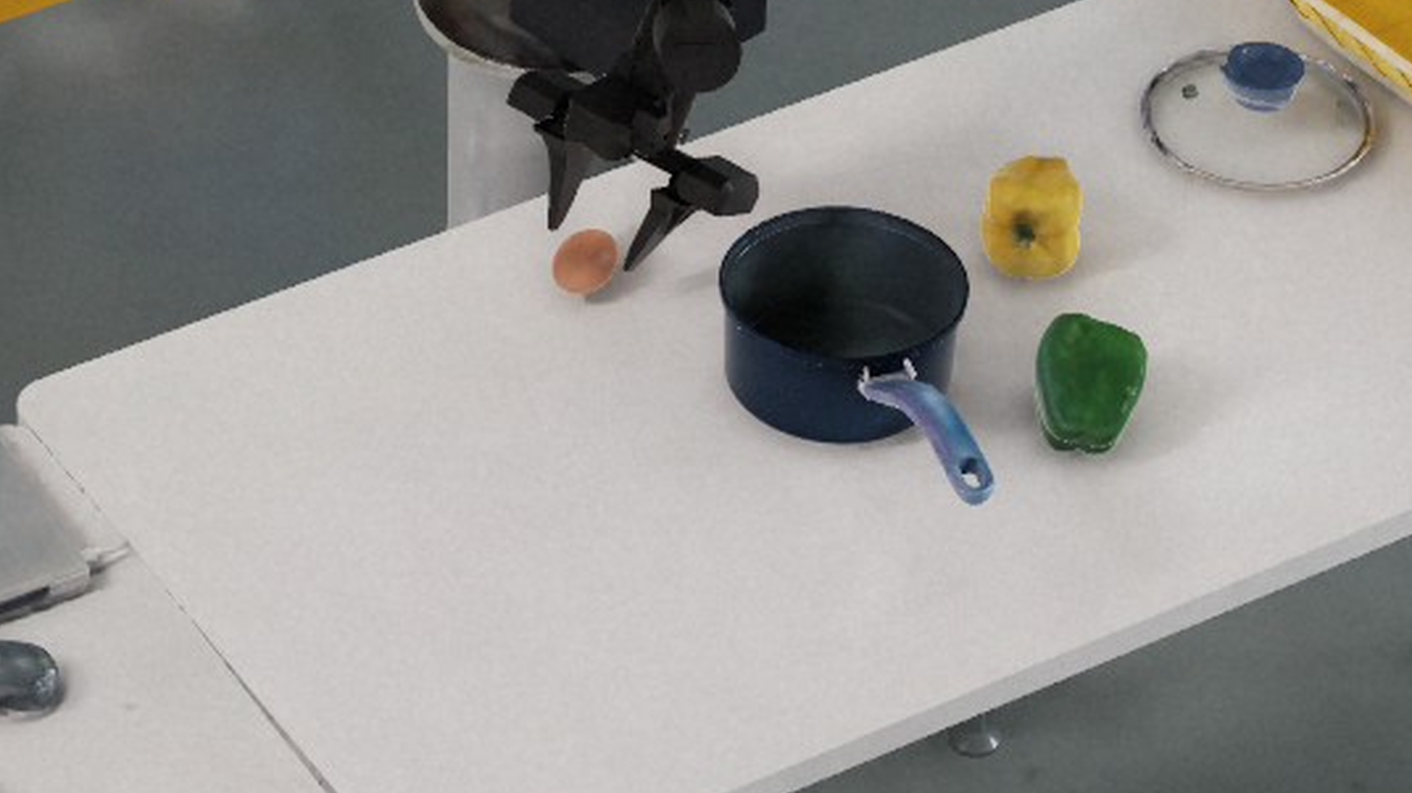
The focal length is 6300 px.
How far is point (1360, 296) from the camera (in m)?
4.511
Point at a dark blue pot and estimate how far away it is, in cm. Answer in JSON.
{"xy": [846, 296], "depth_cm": 448.8}
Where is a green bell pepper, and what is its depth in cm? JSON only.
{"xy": [1089, 393], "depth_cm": 435.2}
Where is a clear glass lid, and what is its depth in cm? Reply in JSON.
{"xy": [1318, 125], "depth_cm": 462.9}
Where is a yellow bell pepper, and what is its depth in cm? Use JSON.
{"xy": [1012, 235], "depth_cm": 450.2}
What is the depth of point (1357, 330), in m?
4.481
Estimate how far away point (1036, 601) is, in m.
4.256
